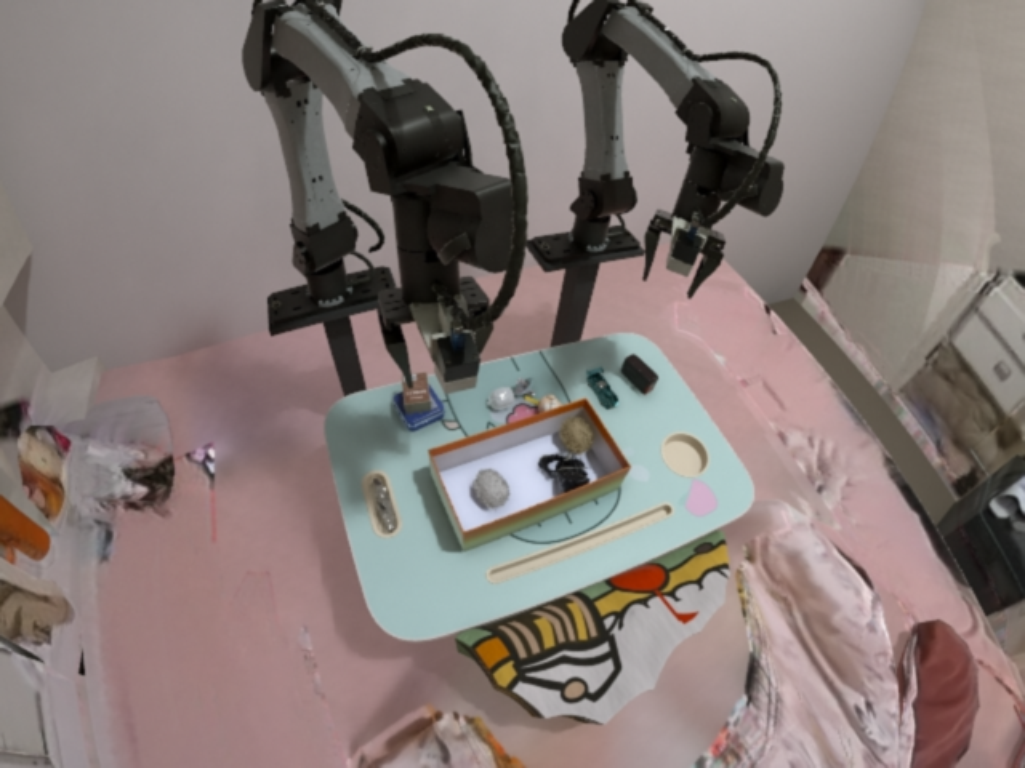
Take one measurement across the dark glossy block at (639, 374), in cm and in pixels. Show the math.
True size ~ 6.7 cm
Endpoints: (624, 359), (653, 387)
Size in the image = sqrt((653 - 624)**2 + (387 - 359)**2) = 40 px
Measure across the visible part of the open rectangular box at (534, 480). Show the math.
True size ~ 14.0 cm
Endpoints: (511, 422), (549, 518)
Size in the image = sqrt((549 - 511)**2 + (518 - 422)**2) = 103 px
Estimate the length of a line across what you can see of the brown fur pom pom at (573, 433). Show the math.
True size ~ 5.6 cm
Endpoints: (562, 422), (589, 449)
Size in the image = sqrt((589 - 562)**2 + (449 - 422)**2) = 38 px
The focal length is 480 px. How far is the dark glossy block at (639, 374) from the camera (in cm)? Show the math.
Distance = focal length * true size / size in the image = 480 * 6.7 / 40 = 80.4 cm
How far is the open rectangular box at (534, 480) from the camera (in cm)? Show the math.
Distance = focal length * true size / size in the image = 480 * 14.0 / 103 = 65.2 cm
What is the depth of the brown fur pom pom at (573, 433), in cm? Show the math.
Distance = focal length * true size / size in the image = 480 * 5.6 / 38 = 70.7 cm
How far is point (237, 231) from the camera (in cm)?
89.1
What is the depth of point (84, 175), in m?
0.613
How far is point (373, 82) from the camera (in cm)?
33.1
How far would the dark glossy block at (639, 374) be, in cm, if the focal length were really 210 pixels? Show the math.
Distance = focal length * true size / size in the image = 210 * 6.7 / 40 = 35.2 cm
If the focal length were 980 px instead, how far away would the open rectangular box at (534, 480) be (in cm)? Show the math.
Distance = focal length * true size / size in the image = 980 * 14.0 / 103 = 133.2 cm
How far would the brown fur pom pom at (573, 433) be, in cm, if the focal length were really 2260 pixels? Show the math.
Distance = focal length * true size / size in the image = 2260 * 5.6 / 38 = 333.1 cm
